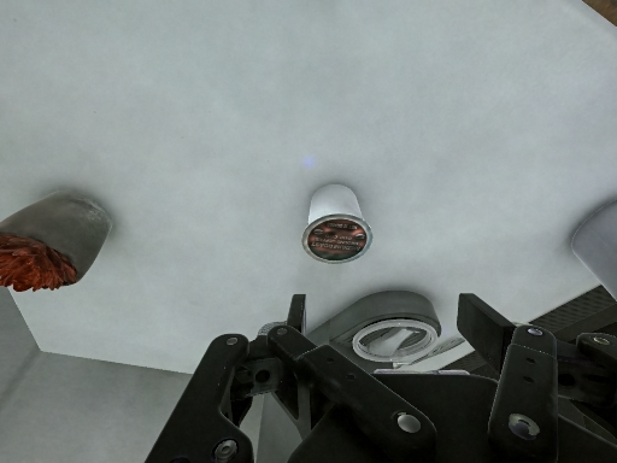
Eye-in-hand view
Q: Ranking the spot at pixel (327, 358) and the small pot at (50, 257) by distance from the camera, which comes out farther?
A: The small pot at (50, 257)
Q: Please tell me the depth of the white coffee pod at (345, 227) as seen from the camera.
A: 18.8 centimetres
Q: I need to know: is the spot at pixel (579, 64) over 30 centimetres from the camera? (yes/no)
A: No
Q: Give the 3D distance separating the white coffee pod at (345, 227) and the spot at pixel (422, 258).
A: 12.9 centimetres
Q: does the spot at pixel (62, 245) exceed 46 centimetres in distance from the camera
(yes/no)
A: No
Q: Which one's further back, the spot at pixel (422, 258) or the spot at pixel (579, 171)?
A: The spot at pixel (422, 258)
